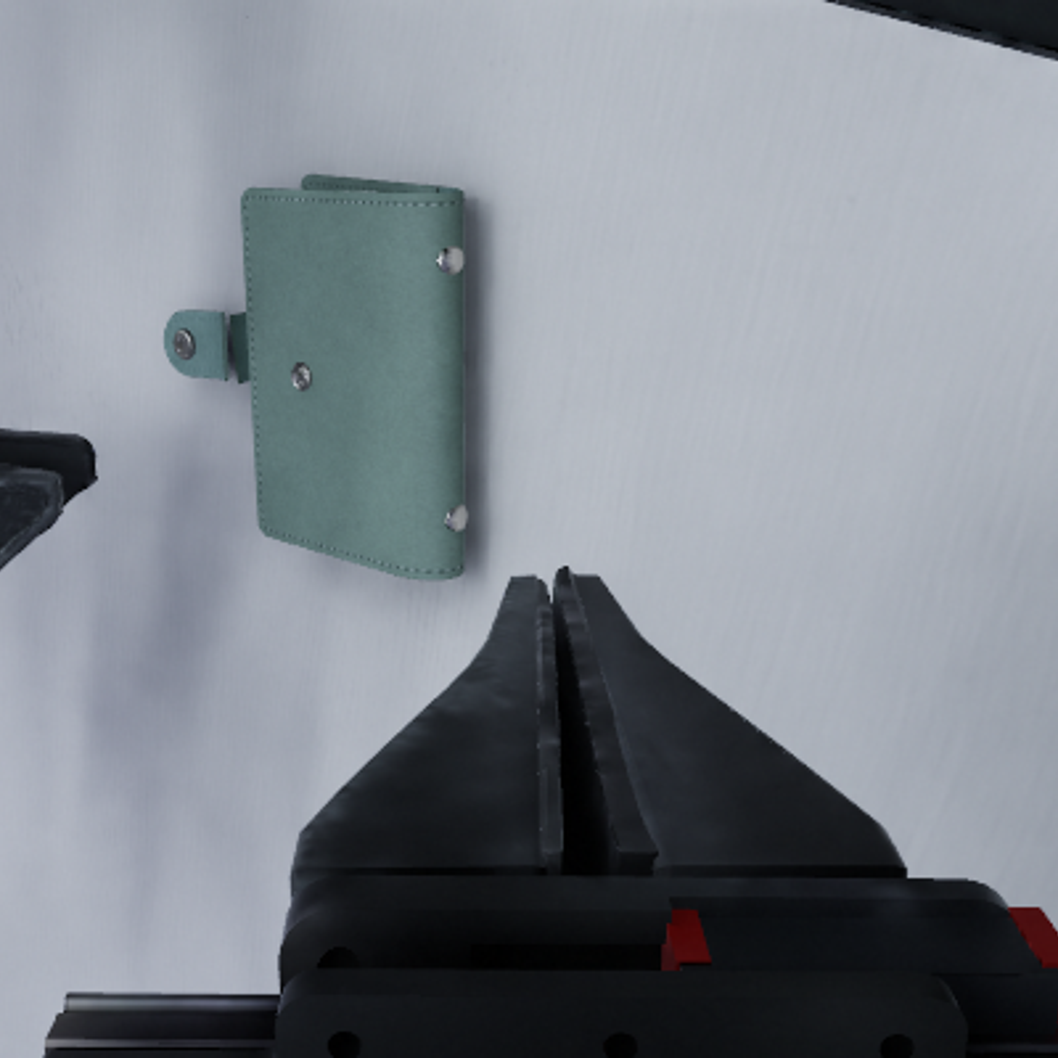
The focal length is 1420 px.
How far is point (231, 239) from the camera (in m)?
0.456
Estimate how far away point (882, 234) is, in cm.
29.6
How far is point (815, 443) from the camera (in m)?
0.318
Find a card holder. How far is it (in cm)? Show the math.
Location: (376, 485)
Edge pixels: (347, 177), (350, 560)
Size in the image = sqrt((350 - 347)**2 + (560 - 177)**2) = 383 px
Actual size ~ 11.0 cm
Depth = focal length * actual size / size in the image = 1420 * 11.0 / 383 = 40.8 cm
